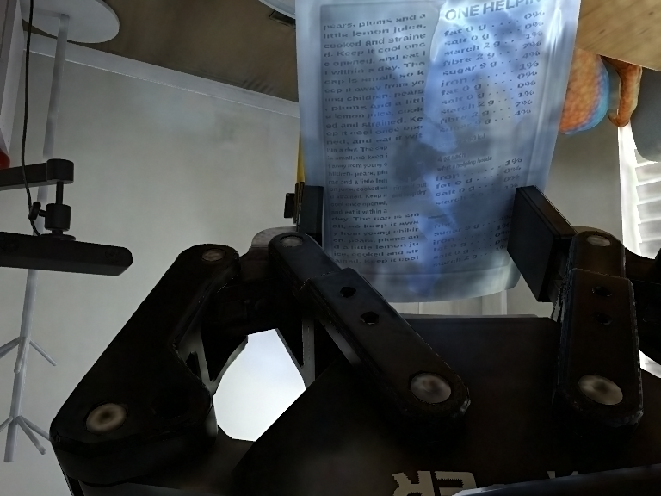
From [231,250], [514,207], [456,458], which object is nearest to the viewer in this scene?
[456,458]

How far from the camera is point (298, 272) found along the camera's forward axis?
10.9 cm

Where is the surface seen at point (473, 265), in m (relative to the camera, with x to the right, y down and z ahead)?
(0.046, 0.006, 0.160)

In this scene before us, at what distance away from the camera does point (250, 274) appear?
4.68 inches

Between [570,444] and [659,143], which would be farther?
[659,143]

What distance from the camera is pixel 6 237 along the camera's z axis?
558 millimetres

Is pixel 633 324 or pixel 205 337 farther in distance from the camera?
pixel 205 337

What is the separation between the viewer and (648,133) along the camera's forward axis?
46.74 inches

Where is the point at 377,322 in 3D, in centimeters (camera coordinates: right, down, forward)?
(0.8, 1.3, 8.7)

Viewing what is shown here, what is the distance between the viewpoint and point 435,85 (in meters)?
0.142

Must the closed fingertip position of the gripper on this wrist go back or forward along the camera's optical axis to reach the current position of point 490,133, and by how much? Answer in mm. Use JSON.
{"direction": "back", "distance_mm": 23}

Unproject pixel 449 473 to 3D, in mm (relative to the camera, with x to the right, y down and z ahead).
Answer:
(16, 31, 69)

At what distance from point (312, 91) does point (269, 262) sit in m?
0.056

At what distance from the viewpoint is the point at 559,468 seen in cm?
7.0

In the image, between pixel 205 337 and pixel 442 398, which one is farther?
pixel 205 337

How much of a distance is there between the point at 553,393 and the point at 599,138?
175.2 centimetres

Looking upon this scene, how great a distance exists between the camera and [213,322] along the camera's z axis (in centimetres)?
12.1

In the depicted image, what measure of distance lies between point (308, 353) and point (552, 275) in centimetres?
7.1

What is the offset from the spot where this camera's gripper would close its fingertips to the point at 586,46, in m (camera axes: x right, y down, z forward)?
(0.215, -0.177, 0.304)

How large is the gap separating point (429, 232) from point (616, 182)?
1.610m

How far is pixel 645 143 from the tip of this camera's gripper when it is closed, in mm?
1280

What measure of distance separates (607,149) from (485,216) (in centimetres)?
164.5

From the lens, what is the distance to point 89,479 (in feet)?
0.242

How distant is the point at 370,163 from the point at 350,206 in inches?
0.59

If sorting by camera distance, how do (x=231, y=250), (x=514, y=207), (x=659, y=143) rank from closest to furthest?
1. (x=231, y=250)
2. (x=514, y=207)
3. (x=659, y=143)

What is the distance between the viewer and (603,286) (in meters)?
0.098

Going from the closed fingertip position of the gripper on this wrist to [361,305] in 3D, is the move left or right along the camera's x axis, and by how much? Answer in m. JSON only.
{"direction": "left", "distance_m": 0.022}
